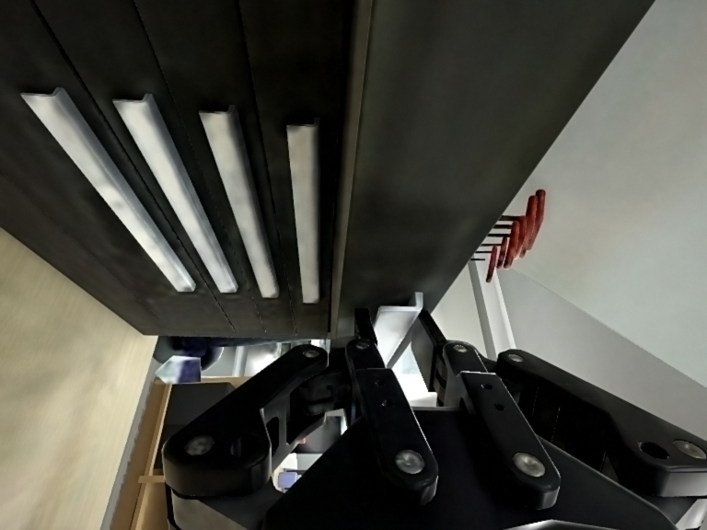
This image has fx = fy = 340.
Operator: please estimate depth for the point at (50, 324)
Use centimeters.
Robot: 39.0 centimeters.
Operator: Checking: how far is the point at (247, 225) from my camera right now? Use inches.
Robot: 11.7 inches.
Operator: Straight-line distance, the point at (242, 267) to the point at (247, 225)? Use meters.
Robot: 0.093 meters.
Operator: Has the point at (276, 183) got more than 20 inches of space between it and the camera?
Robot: No.
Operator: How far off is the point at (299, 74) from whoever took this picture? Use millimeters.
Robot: 188 millimeters.
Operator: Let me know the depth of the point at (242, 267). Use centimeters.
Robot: 37.7 centimeters.
